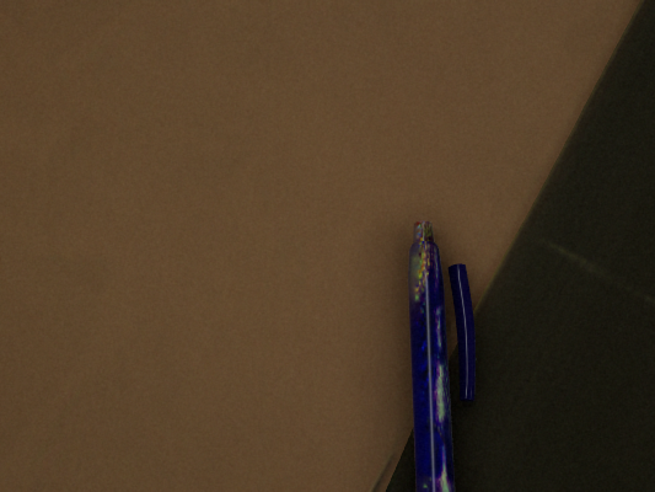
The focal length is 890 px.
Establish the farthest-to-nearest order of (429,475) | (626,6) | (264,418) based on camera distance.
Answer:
(626,6) → (264,418) → (429,475)

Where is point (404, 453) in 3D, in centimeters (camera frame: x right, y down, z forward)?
(2.3, 6.0, 25.9)

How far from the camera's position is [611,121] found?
291mm

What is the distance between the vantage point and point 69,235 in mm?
293

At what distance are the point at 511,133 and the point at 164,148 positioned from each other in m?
0.117

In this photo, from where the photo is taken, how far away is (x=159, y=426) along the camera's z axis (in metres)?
0.269

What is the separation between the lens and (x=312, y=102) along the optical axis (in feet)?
0.995

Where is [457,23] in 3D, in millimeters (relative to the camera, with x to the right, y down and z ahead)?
(46, -78, 310)

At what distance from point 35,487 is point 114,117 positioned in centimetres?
12.3

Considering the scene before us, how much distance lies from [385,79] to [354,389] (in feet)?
0.352

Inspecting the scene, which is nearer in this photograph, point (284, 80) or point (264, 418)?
point (264, 418)

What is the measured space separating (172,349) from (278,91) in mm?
95

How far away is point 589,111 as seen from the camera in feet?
0.960

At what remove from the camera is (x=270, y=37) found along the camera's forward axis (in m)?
0.313

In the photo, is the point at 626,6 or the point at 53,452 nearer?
the point at 53,452

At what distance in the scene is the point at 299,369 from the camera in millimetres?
271

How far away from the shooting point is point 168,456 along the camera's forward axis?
0.265 metres
